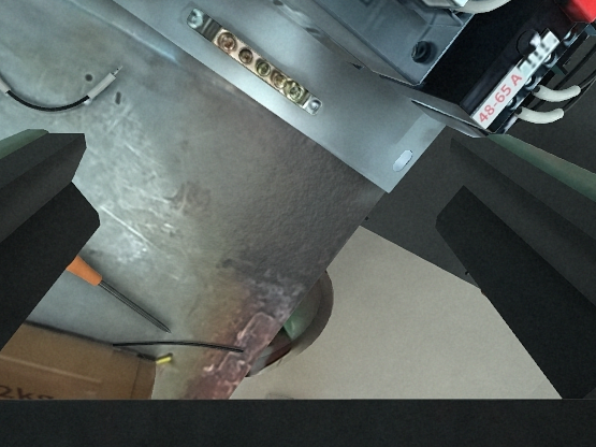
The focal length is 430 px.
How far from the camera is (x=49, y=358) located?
12.03 inches

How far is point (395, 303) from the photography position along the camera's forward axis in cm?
125.1

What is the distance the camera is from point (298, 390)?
1.33 metres

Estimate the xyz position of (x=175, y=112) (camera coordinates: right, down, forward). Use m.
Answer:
(-0.081, -0.073, 0.273)

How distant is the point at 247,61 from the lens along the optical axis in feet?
0.79

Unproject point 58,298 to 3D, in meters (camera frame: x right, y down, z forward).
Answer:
(-0.181, 0.056, 0.316)

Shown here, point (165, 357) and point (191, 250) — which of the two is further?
point (165, 357)

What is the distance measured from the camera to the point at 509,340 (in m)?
1.42

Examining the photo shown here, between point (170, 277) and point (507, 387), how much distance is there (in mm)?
1532

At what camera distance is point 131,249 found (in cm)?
31.1

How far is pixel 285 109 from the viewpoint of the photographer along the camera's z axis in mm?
277

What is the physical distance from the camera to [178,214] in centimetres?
30.6

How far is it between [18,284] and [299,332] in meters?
1.04

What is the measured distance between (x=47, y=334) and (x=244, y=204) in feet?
0.59

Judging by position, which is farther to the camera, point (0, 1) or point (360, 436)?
point (0, 1)

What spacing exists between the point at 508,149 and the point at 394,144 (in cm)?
22.8

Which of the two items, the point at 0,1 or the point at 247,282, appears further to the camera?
the point at 247,282
